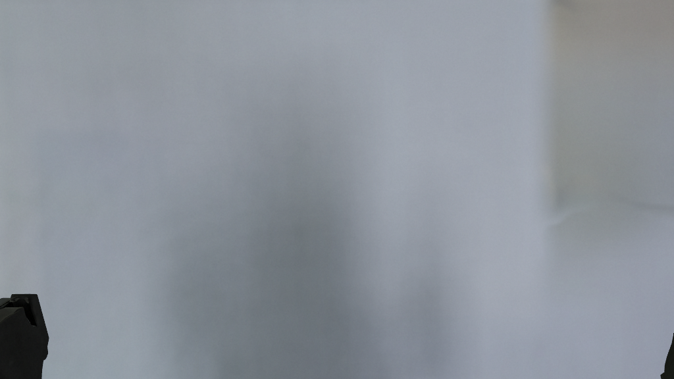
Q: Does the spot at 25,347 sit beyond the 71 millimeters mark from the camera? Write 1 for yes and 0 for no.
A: 1
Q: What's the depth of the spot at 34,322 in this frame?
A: Approx. 99 millimeters.
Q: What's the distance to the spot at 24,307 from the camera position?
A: Approx. 98 millimeters.
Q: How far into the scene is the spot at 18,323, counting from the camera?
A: Approx. 93 millimeters.
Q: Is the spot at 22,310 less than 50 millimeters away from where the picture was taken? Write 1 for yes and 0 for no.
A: 0
